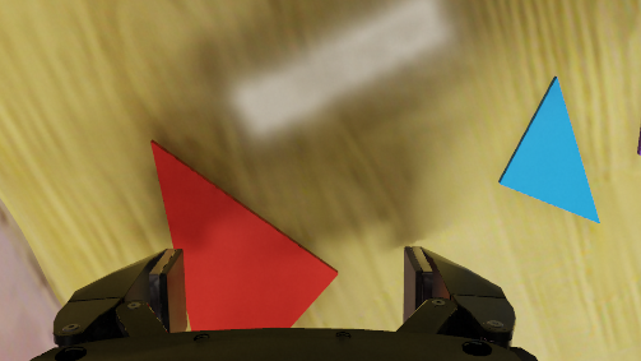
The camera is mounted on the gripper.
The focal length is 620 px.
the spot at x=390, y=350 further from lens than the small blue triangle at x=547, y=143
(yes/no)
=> No
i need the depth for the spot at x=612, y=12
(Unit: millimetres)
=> 208 millimetres.
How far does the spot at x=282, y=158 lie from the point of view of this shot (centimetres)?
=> Estimated at 22.5 centimetres.
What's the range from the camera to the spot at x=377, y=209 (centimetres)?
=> About 23.3 centimetres.
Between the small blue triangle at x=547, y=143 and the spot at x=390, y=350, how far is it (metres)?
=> It's about 0.143 metres.
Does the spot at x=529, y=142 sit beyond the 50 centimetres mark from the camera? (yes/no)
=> No
